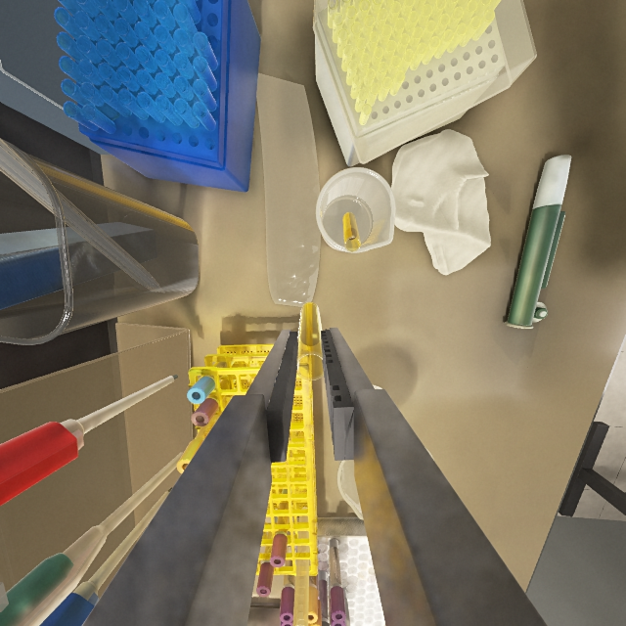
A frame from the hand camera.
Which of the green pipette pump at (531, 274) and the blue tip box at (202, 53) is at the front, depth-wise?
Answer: blue tip box
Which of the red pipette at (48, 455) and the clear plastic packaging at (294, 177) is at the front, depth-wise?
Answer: red pipette
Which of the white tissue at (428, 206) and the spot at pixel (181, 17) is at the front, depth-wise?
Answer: spot at pixel (181, 17)
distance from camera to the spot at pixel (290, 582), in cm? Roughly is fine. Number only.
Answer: 25
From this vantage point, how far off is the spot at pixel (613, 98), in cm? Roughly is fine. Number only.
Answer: 21
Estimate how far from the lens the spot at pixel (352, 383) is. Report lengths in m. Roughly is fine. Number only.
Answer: 0.05
